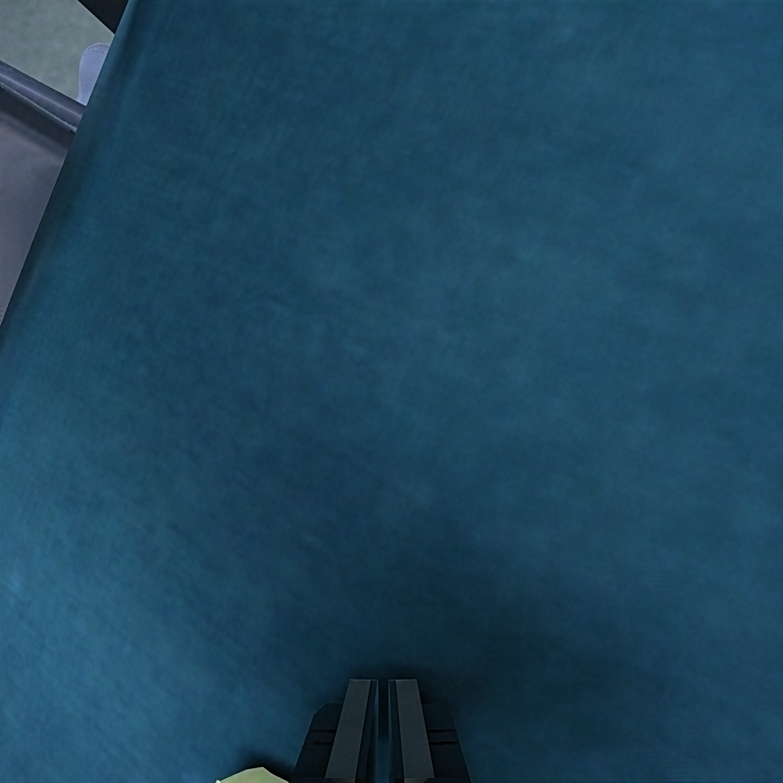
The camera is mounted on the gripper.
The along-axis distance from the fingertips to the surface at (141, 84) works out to two centimetres.
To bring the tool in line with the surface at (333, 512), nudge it left.
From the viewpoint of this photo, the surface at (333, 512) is twelve centimetres away.
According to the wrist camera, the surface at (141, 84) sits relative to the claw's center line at eighteen centimetres up.
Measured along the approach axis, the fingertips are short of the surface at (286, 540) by two centimetres.
